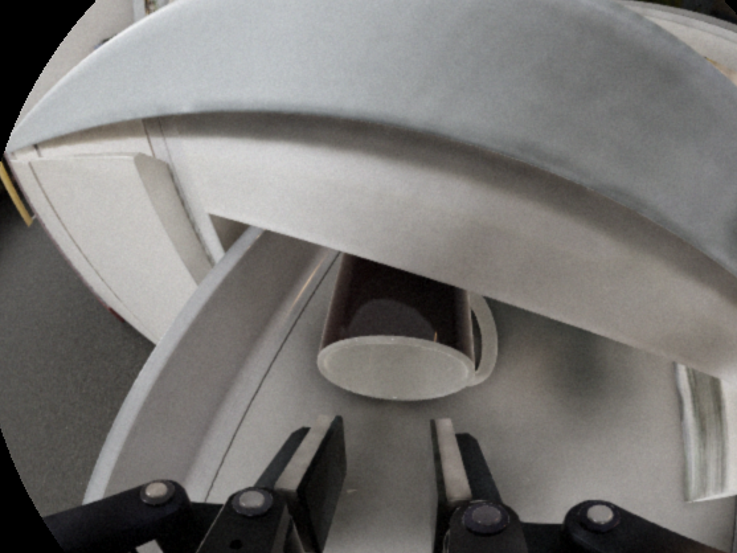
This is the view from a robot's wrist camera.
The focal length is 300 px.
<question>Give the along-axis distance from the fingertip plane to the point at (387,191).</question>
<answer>0.7 in</answer>
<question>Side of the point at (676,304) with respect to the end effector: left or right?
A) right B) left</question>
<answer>A</answer>
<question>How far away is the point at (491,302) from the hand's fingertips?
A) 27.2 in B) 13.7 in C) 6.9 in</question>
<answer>C</answer>
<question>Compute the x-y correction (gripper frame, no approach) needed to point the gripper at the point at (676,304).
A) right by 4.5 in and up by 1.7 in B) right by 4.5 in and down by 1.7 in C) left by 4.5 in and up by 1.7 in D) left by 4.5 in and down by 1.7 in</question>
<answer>A</answer>
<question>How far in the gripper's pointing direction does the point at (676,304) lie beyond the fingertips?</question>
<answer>0.2 in</answer>
